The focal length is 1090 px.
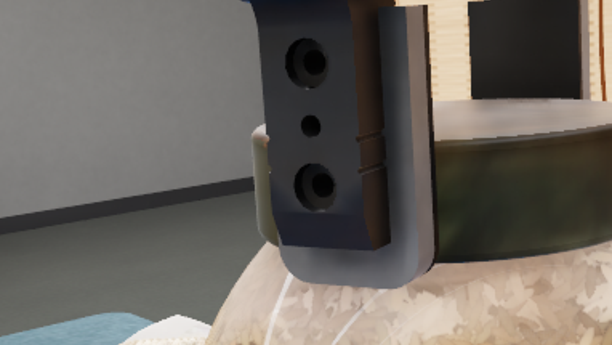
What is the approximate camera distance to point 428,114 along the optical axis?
0.476 ft

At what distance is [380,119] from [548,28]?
0.239 feet

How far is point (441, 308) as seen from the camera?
158 millimetres

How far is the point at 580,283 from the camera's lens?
0.163 m

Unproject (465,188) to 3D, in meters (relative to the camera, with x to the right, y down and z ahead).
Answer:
(0.022, 0.002, 0.149)

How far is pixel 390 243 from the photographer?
0.476 ft

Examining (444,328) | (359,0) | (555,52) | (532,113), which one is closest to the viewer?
(359,0)

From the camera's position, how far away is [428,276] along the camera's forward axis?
15.9 cm

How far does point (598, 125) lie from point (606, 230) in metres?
0.015

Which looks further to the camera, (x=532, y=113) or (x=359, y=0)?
(x=532, y=113)

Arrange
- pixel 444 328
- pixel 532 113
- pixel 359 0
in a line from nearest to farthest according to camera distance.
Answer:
pixel 359 0
pixel 444 328
pixel 532 113

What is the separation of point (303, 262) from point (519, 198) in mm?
32

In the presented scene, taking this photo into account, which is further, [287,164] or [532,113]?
[532,113]

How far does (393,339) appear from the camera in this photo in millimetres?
155

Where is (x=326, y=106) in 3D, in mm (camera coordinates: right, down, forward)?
(3, -8, 139)

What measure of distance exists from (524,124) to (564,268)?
23mm

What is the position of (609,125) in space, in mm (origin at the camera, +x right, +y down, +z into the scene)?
(44, -7, 156)

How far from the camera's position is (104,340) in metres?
0.951

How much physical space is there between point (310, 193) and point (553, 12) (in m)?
0.080

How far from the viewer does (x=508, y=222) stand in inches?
5.91

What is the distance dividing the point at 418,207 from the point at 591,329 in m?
0.040

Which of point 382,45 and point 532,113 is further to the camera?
point 532,113

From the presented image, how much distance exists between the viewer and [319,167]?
14.3cm
